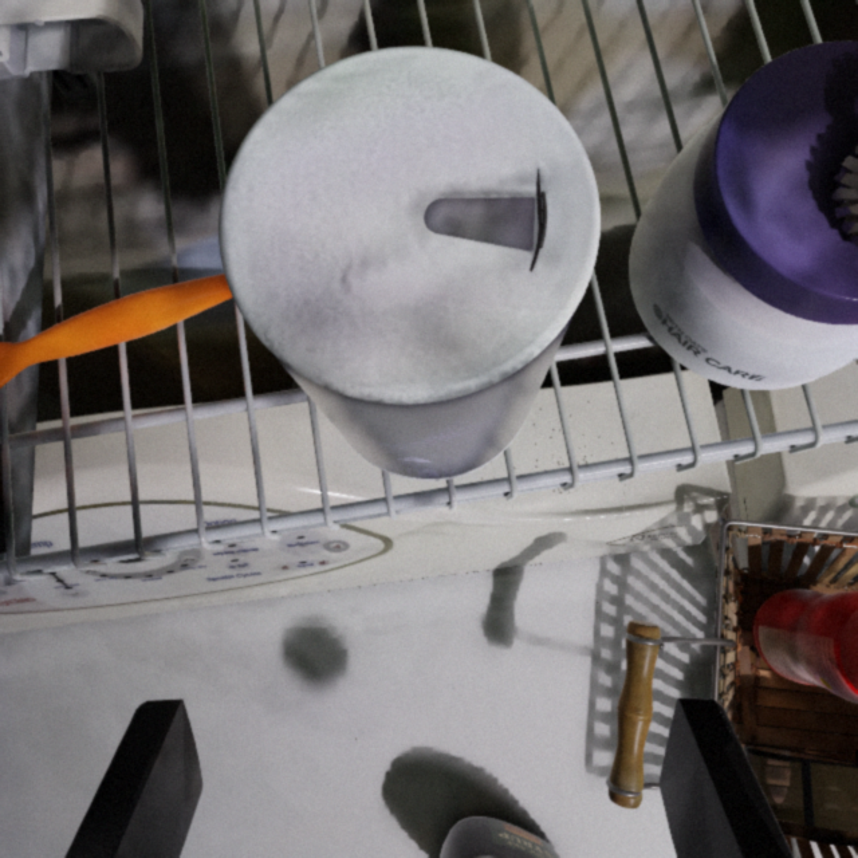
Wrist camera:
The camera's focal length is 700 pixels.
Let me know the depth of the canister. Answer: Roughly 15.3 centimetres.
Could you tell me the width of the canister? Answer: About 8.3 centimetres.
